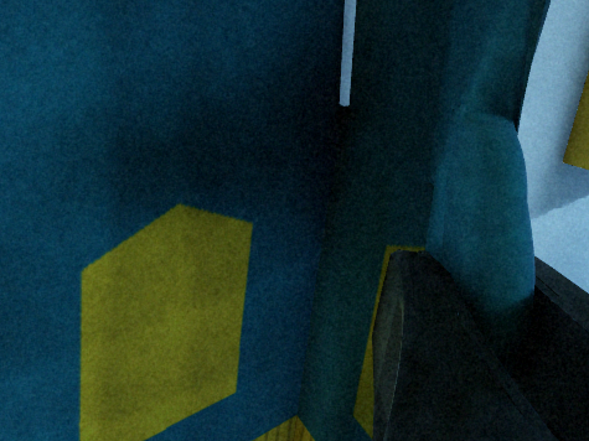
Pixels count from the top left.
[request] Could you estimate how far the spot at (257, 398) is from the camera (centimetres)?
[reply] About 27.2 centimetres.
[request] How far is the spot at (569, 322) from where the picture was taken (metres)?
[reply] Estimated at 0.101 metres.
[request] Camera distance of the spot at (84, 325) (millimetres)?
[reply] Roughly 196 millimetres from the viewpoint.
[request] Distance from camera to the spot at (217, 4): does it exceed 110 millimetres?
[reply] yes
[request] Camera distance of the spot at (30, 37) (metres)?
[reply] Maybe 0.157 metres.
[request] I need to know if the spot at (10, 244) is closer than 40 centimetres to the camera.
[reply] yes
